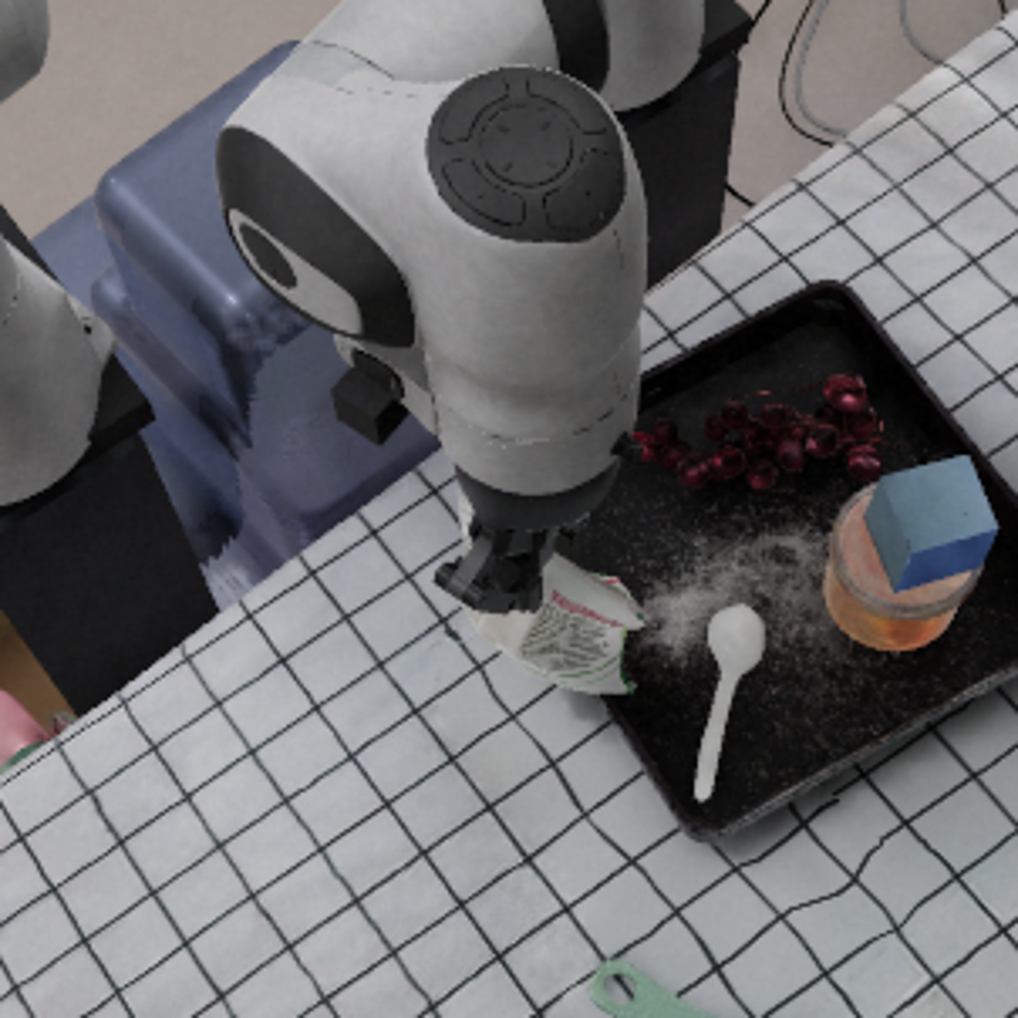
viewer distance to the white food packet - 0.97 m.
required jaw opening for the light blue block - 0.07 m.
